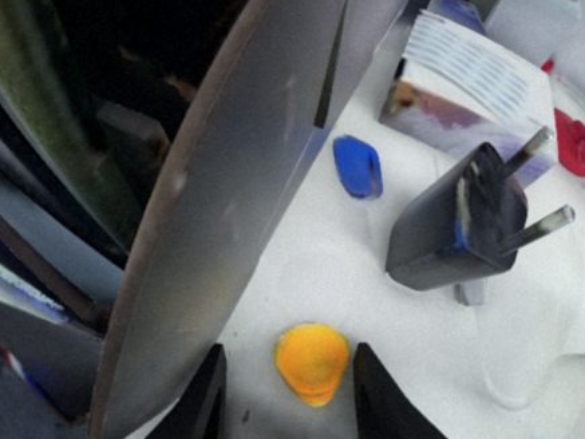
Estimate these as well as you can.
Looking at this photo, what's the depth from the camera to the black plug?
8.7 centimeters
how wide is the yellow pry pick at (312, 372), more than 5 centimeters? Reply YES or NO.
NO
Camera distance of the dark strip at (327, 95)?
8.1 centimeters
